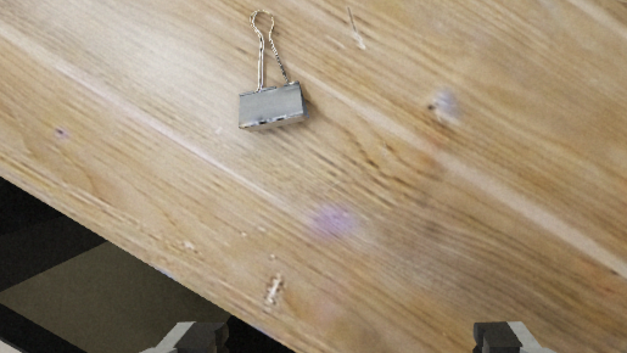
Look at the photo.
1. How much distance separates the camera from the spot at 27,325?
1. 732 mm 2. 2688 mm 3. 1403 mm 4. 5150 mm
3. 1403 mm
2. Can you tell how far the grey binder clip at 279,106 is from the camera?
1. 580 mm 2. 1700 mm 3. 338 mm 4. 993 mm
3. 338 mm
3. how far away is the spot at 59,132 from the camera in this shot
1. 389 mm 2. 128 mm 3. 224 mm
1. 389 mm
